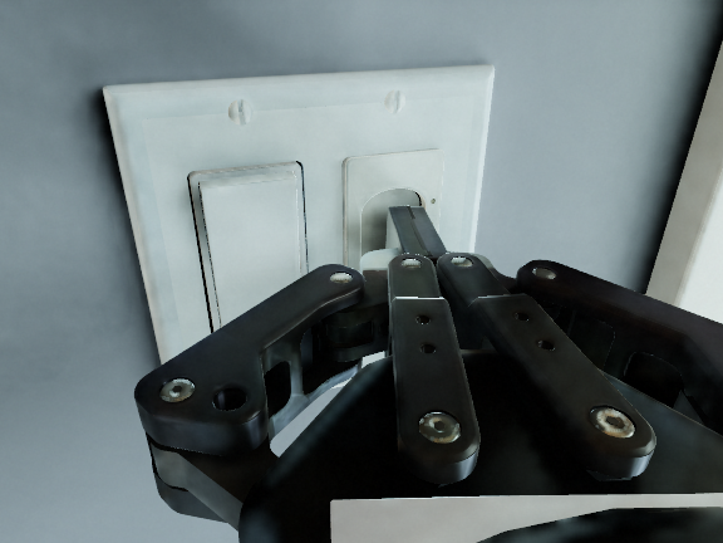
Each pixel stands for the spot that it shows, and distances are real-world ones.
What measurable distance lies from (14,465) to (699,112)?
0.28 m

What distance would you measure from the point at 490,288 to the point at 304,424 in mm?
116

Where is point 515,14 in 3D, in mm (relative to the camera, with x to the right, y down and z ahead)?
(47, -79, 158)

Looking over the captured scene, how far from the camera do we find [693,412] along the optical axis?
3.87 inches

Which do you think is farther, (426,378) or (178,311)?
(178,311)

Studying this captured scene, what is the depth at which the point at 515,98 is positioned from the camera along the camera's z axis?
0.17 meters

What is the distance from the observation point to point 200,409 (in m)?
0.08

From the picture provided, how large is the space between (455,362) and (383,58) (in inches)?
3.99

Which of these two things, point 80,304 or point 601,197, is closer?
point 80,304

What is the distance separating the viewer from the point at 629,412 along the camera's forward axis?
0.08m

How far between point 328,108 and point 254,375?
0.09m

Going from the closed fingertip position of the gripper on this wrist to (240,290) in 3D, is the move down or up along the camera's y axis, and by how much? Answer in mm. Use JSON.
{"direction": "down", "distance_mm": 18}

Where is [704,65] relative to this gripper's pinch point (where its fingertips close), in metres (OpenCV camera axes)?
(0.109, -0.062, 0.018)

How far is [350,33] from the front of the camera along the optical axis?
0.14 meters

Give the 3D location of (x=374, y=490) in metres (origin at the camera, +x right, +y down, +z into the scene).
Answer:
(0.002, 0.032, 0.073)

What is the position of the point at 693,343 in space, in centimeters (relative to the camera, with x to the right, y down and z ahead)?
(6.3, 1.4, 10.1)

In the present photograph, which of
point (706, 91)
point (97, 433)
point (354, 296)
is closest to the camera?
point (354, 296)

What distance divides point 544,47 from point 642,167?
0.225 feet

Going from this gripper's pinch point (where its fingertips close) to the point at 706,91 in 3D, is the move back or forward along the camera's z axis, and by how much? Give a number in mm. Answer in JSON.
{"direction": "forward", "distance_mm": 23}

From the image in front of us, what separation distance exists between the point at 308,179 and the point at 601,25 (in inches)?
4.28

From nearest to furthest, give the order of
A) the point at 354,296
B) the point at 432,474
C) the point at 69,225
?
the point at 432,474 < the point at 354,296 < the point at 69,225

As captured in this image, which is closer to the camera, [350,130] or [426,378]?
[426,378]

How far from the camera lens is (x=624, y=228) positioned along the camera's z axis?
0.21 metres

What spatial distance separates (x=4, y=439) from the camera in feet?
0.53

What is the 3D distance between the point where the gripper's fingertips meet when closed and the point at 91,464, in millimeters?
139

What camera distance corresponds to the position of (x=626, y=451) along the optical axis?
7.2 centimetres

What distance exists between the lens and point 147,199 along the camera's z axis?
0.14 m
